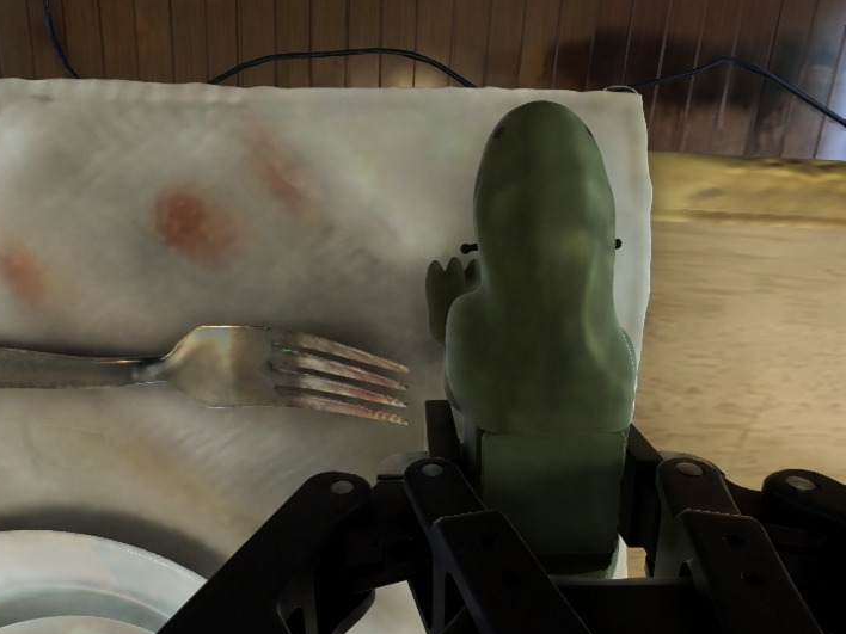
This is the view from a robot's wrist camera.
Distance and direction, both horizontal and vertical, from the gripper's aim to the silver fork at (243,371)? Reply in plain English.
I'd say 8 cm to the left and 1 cm up.
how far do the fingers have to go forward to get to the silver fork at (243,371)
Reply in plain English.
2 cm or so.
